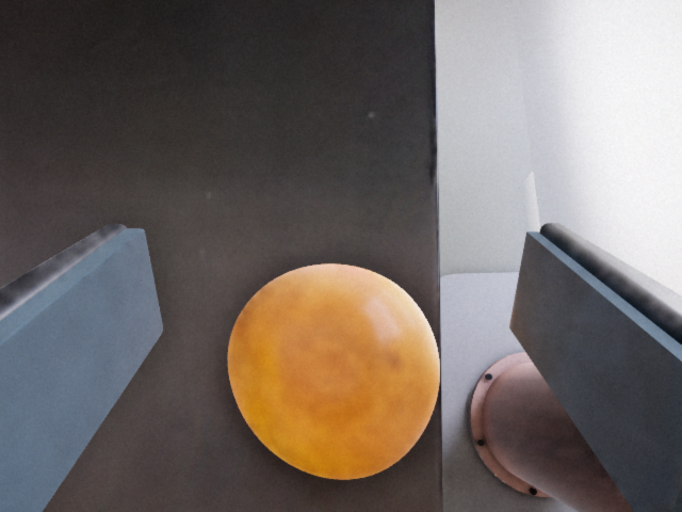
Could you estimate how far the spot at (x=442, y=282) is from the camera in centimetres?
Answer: approx. 73.0 centimeters
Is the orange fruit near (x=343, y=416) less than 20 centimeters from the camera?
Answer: yep
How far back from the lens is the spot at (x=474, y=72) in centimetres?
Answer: approx. 87.5 centimeters
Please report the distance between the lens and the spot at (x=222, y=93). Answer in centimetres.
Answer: approx. 13.1 centimeters
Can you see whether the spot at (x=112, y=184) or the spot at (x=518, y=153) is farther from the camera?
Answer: the spot at (x=518, y=153)
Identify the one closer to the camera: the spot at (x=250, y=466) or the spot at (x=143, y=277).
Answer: the spot at (x=143, y=277)
